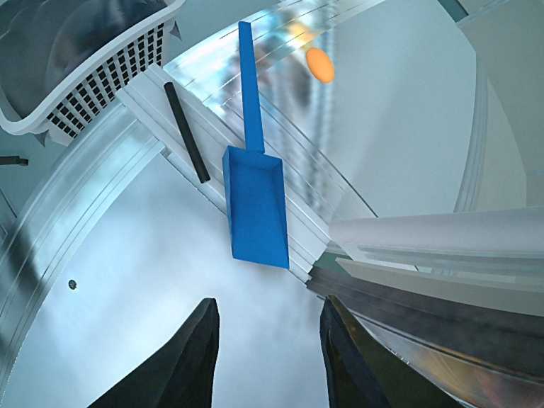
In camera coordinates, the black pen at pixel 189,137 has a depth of 8.5 inches.
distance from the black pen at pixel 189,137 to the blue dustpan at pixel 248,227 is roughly 4.2 inches
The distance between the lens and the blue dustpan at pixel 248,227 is 9.0 inches.
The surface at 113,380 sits 6.7 inches from the camera.
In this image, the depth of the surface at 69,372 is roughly 5.9 inches.
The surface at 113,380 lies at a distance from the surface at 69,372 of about 2.3 inches.
